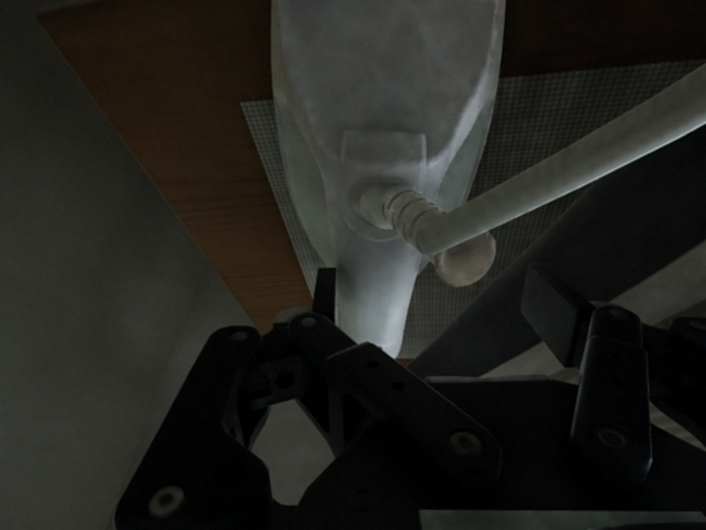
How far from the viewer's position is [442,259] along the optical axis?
0.295 ft

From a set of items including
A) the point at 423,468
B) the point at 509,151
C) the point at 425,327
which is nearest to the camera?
the point at 423,468

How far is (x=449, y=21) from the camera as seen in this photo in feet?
0.47

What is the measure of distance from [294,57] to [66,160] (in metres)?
0.51

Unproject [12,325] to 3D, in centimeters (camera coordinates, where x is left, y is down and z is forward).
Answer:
(35.9, 6.4, 44.2)

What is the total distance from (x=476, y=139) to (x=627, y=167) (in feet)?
0.23

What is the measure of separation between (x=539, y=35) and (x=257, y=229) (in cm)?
22.9

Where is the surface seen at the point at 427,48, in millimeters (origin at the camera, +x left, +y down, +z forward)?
(-24, -71, 137)

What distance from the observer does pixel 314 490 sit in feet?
0.23

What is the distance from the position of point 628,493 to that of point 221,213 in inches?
12.05

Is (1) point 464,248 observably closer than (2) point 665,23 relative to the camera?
Yes

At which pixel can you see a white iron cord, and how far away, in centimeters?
(551, 174), 6.2 centimeters

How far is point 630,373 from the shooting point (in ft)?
0.29

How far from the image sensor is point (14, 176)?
45.2 centimetres

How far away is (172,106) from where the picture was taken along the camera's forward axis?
0.26m

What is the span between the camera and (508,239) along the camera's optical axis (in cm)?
32.3

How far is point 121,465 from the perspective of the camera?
1.913ft

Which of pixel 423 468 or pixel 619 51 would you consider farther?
pixel 619 51
